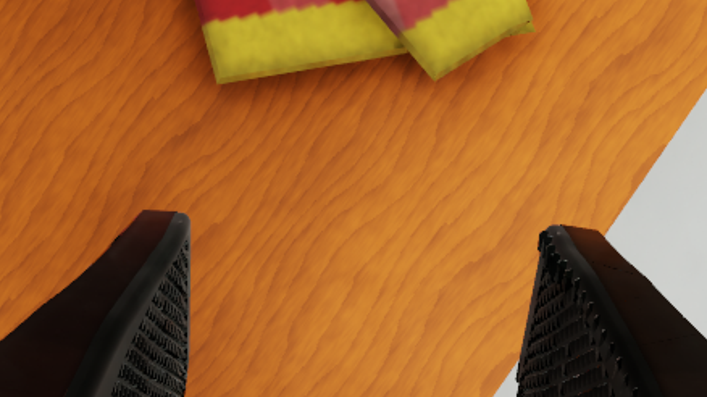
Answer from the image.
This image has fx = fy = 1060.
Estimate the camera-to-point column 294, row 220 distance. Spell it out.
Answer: Twenty-seven centimetres
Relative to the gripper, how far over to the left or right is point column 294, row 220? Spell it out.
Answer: Two centimetres to the left
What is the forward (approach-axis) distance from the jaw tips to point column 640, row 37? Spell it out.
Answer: Fifteen centimetres
